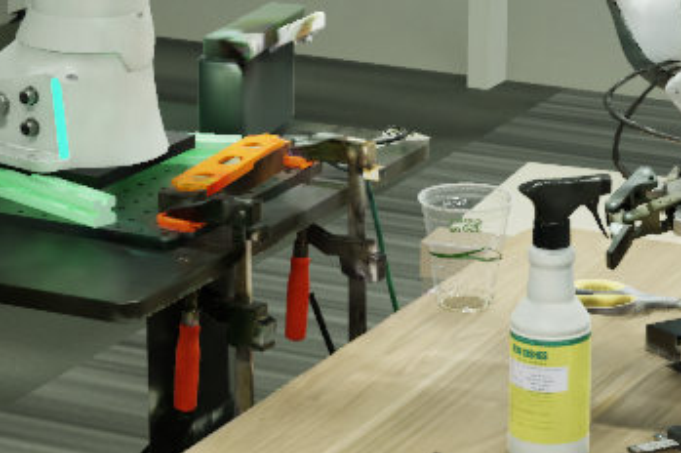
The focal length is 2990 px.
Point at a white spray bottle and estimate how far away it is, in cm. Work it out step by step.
Position in the image: (551, 375)
Edges: (509, 354), (591, 355)
Size in pixels = sqrt((591 - 509)^2 + (355 - 354)^2) = 82 px
Physical size: about 6.9 cm
Depth = focal length * physical size / size in pixels = 2990 * 6.9 / 82 = 251.6 cm
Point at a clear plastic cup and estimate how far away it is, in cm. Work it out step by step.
Position in the image: (475, 213)
Edges: (466, 183), (466, 314)
Size in pixels = 314 - 183 = 131 px
Physical size: about 13.3 cm
Depth = focal length * physical size / size in pixels = 2990 * 13.3 / 131 = 303.6 cm
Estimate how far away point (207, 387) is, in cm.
287.1
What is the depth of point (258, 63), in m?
2.949
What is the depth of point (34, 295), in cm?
257.1
